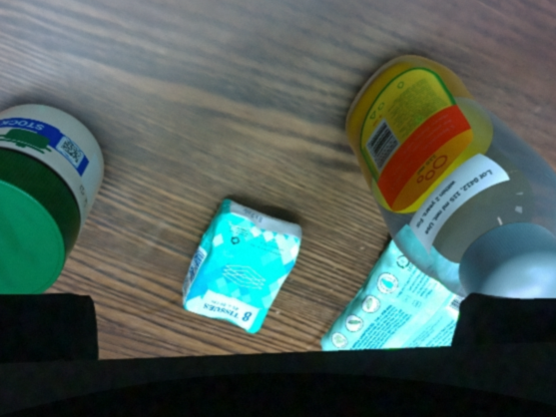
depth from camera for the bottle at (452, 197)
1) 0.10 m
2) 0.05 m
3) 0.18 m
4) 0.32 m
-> 3
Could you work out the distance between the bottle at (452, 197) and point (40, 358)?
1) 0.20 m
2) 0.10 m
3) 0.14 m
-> 3
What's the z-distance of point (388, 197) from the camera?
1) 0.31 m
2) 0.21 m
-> 2
